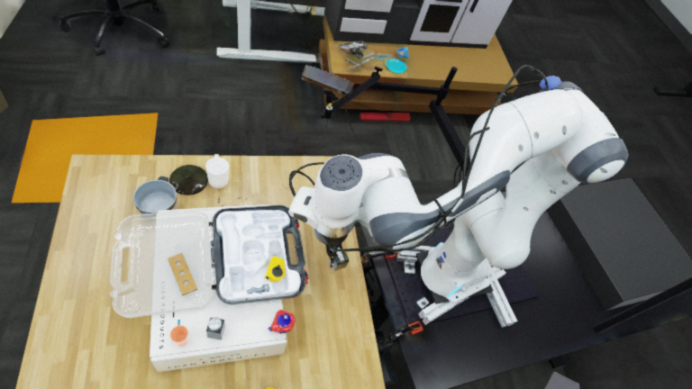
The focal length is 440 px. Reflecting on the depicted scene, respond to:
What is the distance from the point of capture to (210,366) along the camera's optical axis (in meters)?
1.169

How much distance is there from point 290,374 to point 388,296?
370 millimetres

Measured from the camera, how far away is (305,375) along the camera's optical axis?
1.202m

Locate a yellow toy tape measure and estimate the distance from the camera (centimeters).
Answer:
[275, 275], 118.1 centimeters

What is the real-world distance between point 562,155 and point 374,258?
732 millimetres

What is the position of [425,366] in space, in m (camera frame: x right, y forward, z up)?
(0.228, 1.267, -0.491)

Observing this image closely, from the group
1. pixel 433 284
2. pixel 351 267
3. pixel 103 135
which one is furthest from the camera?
pixel 103 135

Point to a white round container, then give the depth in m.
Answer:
(219, 180), 1.446 m

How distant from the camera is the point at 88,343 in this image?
114.4cm

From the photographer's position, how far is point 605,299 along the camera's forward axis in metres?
1.479

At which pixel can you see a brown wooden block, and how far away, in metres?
(184, 289), 1.138 metres

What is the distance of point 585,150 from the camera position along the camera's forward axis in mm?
792

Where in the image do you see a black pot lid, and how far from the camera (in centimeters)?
(192,185), 145.8 centimeters

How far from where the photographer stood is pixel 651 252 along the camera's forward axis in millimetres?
1552

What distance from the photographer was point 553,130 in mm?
749

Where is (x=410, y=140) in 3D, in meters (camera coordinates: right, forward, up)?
(0.412, 2.833, 0.349)

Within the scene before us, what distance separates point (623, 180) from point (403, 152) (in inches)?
50.21

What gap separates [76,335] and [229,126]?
1.647 metres

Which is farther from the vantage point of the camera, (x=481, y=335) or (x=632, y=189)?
(x=632, y=189)

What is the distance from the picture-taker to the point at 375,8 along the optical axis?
2.488 metres

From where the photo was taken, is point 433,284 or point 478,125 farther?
point 433,284

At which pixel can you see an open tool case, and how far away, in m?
(232, 253), 1.202 m
